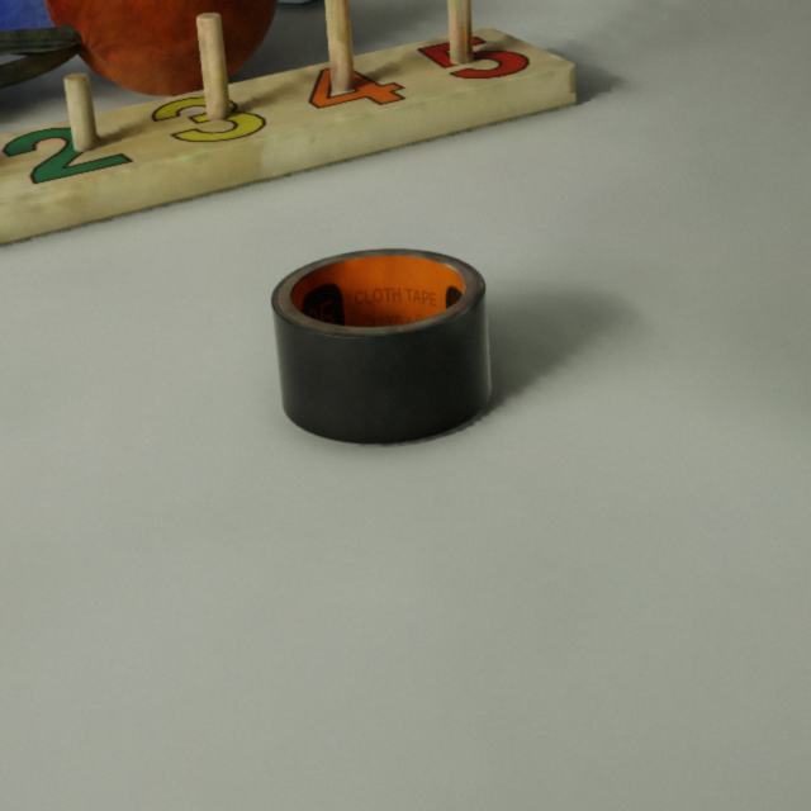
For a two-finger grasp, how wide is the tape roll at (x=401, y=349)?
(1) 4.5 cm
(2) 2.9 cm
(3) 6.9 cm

1

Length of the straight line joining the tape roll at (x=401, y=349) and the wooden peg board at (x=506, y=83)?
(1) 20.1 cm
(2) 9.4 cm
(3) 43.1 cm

1

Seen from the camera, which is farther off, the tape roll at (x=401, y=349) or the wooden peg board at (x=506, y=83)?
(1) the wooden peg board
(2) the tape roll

1

